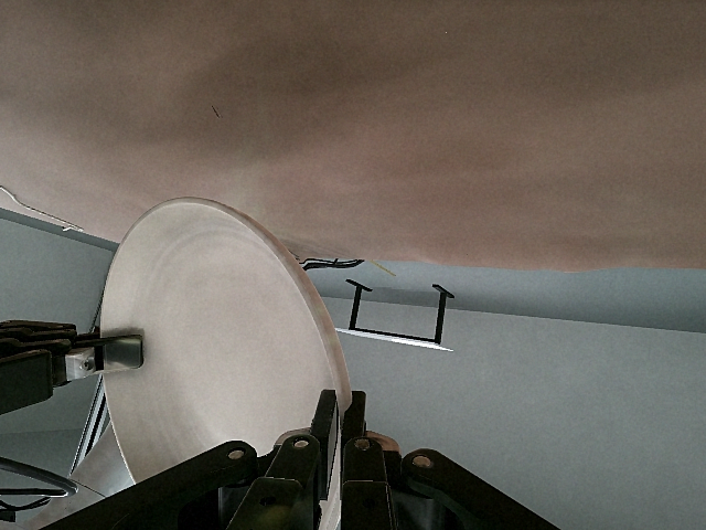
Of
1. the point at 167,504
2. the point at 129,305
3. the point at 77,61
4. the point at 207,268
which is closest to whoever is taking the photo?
the point at 167,504

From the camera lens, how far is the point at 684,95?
0.237 meters

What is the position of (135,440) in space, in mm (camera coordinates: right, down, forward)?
(-144, 116, 241)

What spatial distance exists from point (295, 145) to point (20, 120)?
1.174 feet

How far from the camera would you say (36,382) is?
19.9 centimetres

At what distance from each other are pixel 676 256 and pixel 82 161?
86.2cm

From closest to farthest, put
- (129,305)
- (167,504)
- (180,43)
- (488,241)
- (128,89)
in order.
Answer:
(167,504) → (129,305) → (180,43) → (128,89) → (488,241)

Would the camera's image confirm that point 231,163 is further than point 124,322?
Yes

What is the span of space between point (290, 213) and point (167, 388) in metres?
0.399

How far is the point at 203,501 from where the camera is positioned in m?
0.104

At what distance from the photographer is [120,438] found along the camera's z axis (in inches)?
9.35

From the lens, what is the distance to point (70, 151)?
0.517 m

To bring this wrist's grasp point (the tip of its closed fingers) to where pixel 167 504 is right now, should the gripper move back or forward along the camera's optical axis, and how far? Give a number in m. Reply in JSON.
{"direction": "back", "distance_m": 0.067}

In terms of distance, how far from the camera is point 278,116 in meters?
0.341

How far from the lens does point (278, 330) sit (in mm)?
186

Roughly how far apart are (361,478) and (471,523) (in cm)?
2.8

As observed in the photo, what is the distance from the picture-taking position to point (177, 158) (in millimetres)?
473

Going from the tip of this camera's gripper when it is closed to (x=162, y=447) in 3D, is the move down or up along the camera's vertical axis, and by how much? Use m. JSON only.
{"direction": "down", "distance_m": 0.055}

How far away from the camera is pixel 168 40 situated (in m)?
0.272

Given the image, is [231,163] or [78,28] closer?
[78,28]

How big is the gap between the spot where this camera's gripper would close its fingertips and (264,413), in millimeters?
62

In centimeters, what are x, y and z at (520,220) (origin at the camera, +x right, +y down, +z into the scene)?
(21.6, -5.8, 47.1)

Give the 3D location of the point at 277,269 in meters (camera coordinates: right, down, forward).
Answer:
(-0.037, 0.002, 0.180)

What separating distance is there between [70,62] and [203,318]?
28.1 cm

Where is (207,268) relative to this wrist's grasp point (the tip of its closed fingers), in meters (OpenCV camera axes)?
(-0.082, -0.064, 0.057)

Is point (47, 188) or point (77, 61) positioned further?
point (47, 188)

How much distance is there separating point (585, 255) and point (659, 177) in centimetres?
23.4
